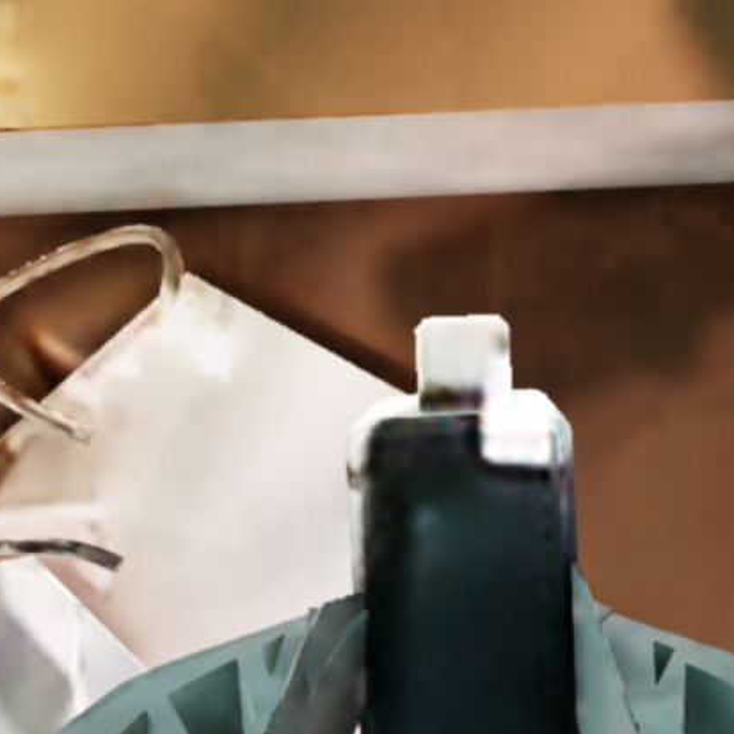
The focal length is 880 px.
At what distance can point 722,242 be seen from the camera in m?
0.20

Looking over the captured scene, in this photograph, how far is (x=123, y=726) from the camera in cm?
8.1

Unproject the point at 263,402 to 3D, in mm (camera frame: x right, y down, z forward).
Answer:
(-21, 7, 198)

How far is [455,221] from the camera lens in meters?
0.20

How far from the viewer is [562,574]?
106 millimetres

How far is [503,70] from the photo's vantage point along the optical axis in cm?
11.7

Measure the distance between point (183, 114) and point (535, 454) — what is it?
65mm

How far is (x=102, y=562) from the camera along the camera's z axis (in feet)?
0.62

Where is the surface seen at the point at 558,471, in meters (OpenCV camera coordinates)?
(0.024, 0.012, 0.105)

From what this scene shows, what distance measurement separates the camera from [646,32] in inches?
4.51

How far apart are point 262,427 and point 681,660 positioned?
0.12 meters

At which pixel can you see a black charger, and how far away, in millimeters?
(471, 697), 108 millimeters

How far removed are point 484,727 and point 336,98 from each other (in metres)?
0.08

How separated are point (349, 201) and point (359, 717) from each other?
0.12 meters

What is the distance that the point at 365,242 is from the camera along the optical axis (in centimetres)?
20.3
